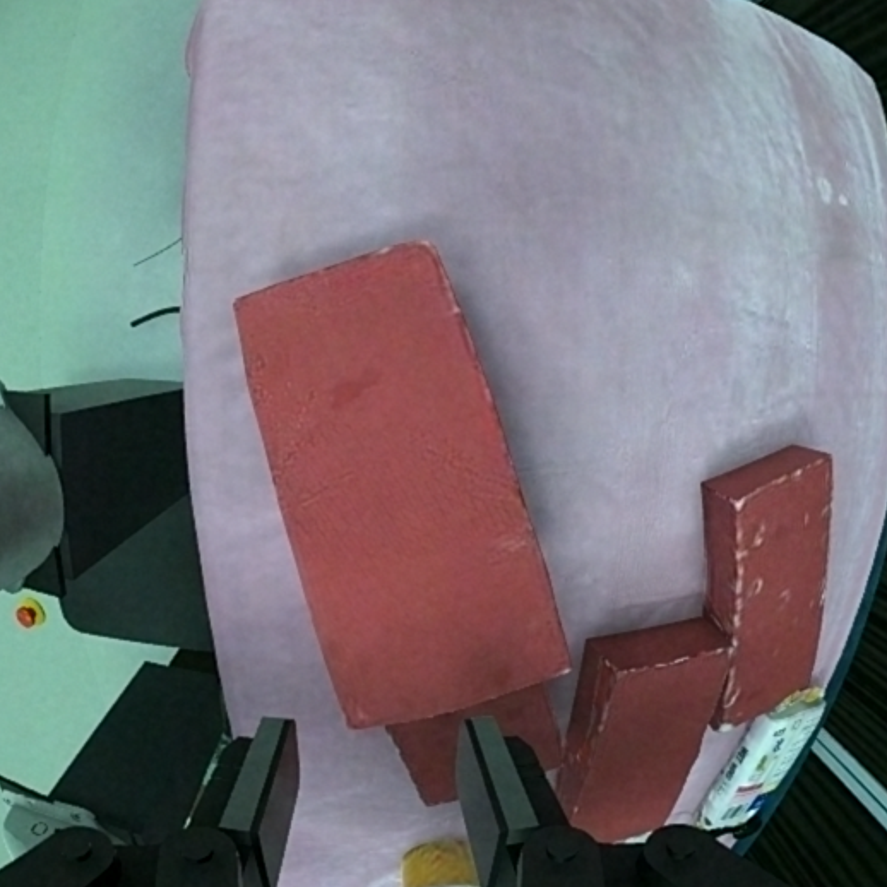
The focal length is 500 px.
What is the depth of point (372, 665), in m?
0.218
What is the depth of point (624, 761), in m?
0.298
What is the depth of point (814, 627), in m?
0.285
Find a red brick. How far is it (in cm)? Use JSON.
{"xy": [451, 552], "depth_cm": 22.4}
